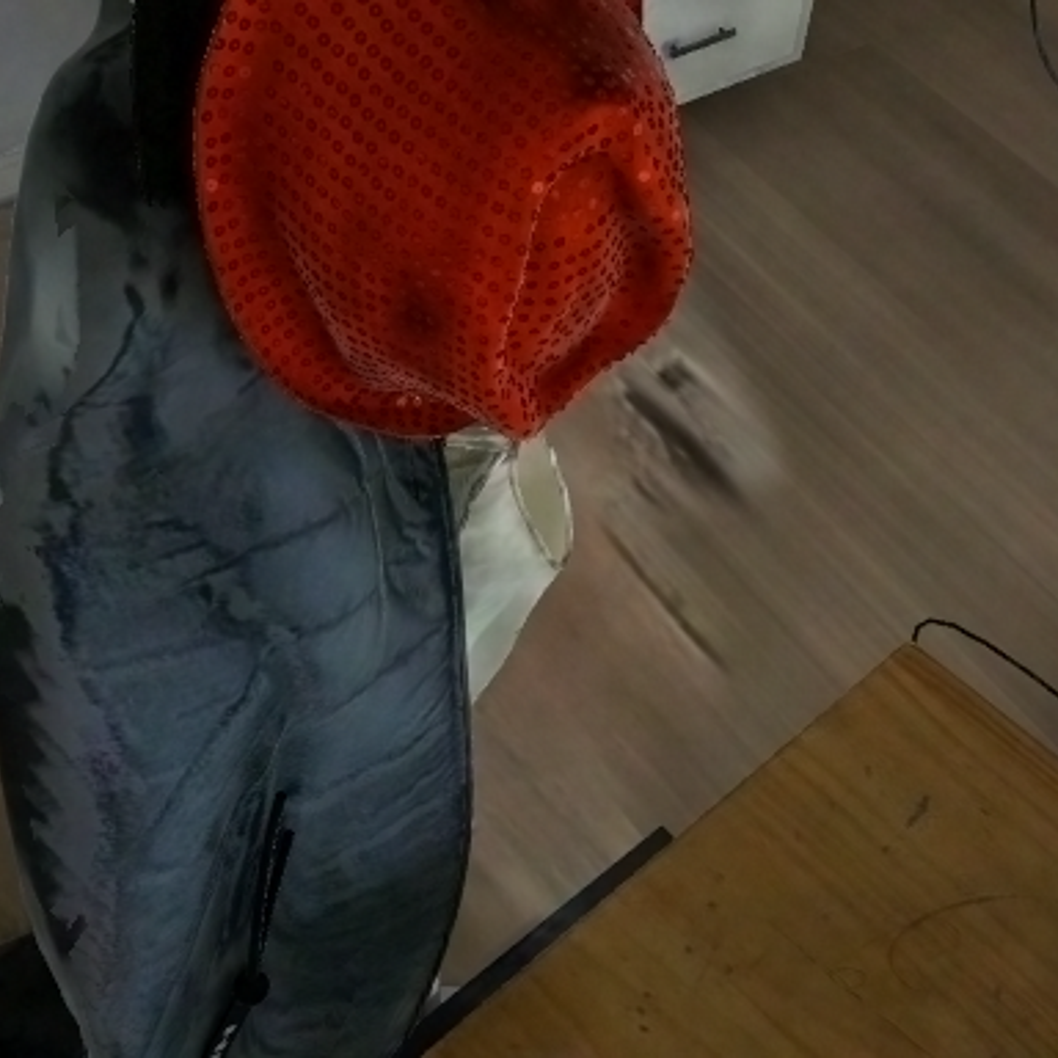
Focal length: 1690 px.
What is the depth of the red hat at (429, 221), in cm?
61.8
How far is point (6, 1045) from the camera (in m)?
1.762
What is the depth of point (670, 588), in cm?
234.2
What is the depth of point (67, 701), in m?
0.795
